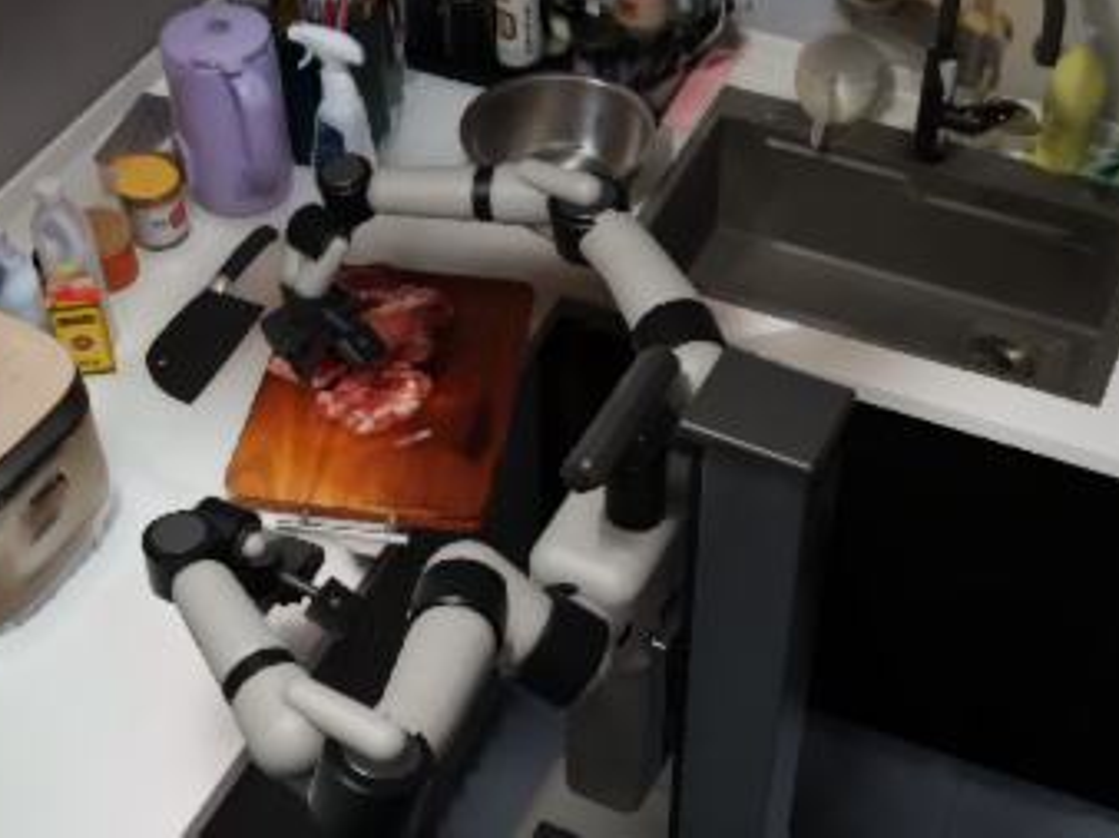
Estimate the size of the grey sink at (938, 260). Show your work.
Actual span ≈ 64.9 cm
Opposite edges: (672, 186), (1112, 309)
Span in pixels = √((1112 − 672)² + (309 − 186)²) = 457 px
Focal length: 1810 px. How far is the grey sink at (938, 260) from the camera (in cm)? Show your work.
Distance from the camera = focal length × actual span / span in pixels = 1810 × 64.9 / 457 = 257.0 cm
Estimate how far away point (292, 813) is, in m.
2.088
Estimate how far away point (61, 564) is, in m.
1.913
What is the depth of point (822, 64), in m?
2.522
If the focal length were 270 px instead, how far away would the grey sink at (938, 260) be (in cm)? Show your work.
Distance from the camera = focal length × actual span / span in pixels = 270 × 64.9 / 457 = 38.3 cm
